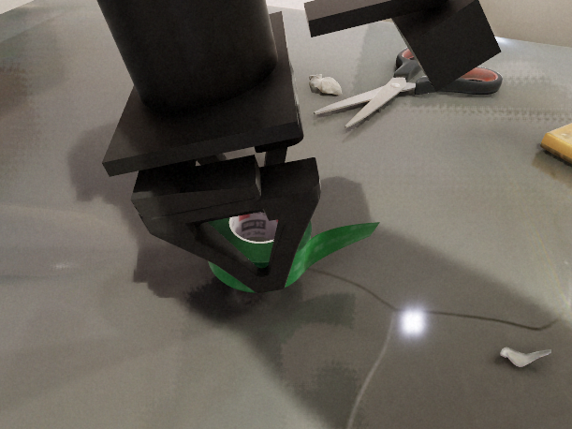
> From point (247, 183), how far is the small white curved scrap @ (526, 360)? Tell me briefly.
Close to 16.3 cm.
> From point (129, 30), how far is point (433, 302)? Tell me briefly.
Close to 19.8 cm.
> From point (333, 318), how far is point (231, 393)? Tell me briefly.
Close to 6.6 cm.
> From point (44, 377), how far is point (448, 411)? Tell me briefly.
Close to 18.0 cm.
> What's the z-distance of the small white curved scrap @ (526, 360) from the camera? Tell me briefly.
Looks like 23.1 cm.
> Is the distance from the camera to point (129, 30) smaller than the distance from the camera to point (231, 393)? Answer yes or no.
Yes.
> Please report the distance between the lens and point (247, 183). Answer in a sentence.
It's about 16.6 cm away.
